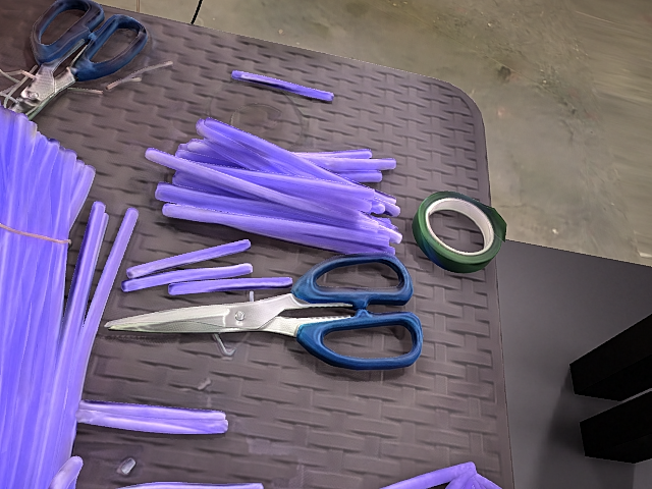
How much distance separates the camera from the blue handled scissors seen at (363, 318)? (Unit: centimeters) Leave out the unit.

31.7

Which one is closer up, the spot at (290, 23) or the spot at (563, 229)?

spot at (563, 229)

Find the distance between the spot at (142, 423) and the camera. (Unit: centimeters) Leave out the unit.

26.8

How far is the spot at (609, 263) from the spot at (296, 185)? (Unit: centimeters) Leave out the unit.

86.9

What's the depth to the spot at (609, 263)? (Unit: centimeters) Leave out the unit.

100.5

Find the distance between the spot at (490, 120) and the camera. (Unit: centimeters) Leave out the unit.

154.7

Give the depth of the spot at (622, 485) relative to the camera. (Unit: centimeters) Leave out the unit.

78.0

